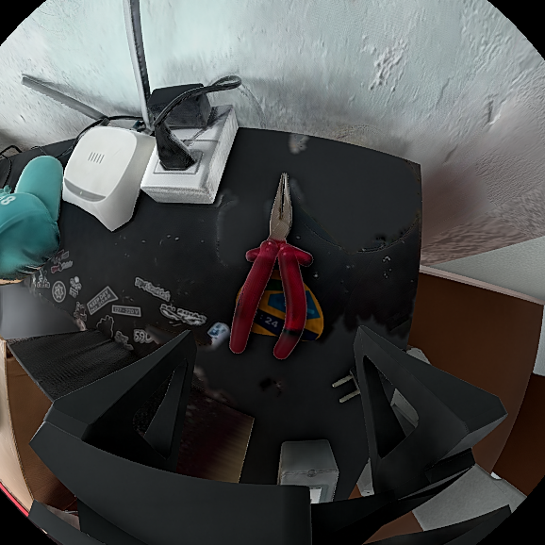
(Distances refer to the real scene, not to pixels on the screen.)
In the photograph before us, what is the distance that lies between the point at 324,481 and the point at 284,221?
24.4cm

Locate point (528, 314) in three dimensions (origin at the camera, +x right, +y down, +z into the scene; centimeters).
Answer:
(166.3, 28.3, 89.1)

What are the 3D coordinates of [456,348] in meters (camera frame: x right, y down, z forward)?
(0.924, 0.383, 0.908)

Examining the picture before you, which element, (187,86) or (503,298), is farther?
(503,298)

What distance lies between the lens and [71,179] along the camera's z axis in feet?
0.75

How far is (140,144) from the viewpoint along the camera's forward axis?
0.22 m

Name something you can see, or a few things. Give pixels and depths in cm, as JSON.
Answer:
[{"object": "white router", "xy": [109, 184], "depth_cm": 21.5}, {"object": "white socket box", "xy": [210, 136], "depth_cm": 19.8}, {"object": "red handled pliers", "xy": [250, 298], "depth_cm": 20.5}, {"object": "turquoise cap", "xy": [28, 236], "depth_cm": 18.5}]

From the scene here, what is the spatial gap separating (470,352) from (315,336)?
1.26 metres

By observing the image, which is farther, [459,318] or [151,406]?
[459,318]

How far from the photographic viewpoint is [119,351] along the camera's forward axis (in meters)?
0.21

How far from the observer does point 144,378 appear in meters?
0.07

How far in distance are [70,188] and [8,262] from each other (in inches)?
5.38

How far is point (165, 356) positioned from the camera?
0.08 metres

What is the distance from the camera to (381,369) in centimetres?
8.1

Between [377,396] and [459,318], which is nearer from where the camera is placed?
[377,396]

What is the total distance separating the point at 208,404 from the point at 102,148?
1.078 ft

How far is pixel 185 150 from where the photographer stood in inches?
6.87

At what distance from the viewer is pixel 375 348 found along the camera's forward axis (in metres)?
0.09
